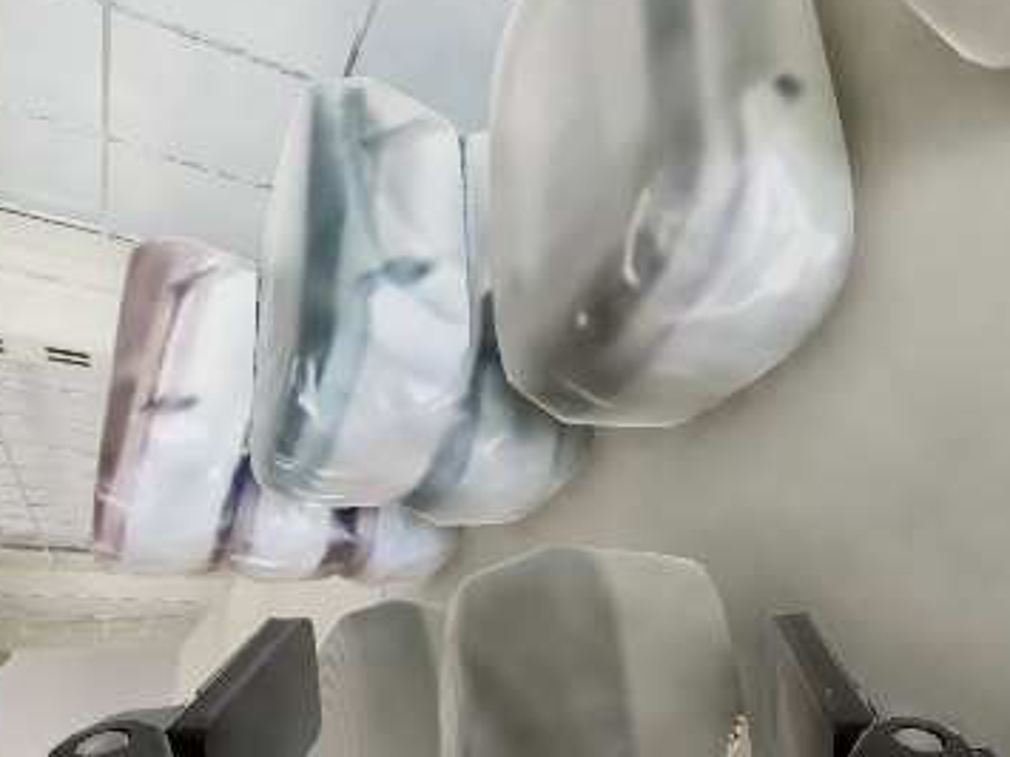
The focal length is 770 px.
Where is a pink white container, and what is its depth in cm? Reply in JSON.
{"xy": [177, 291], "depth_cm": 28.1}
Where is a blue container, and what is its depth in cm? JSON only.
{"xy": [371, 283], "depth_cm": 20.1}
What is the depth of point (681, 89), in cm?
13.7
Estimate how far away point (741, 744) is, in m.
0.120
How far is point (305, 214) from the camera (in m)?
0.206
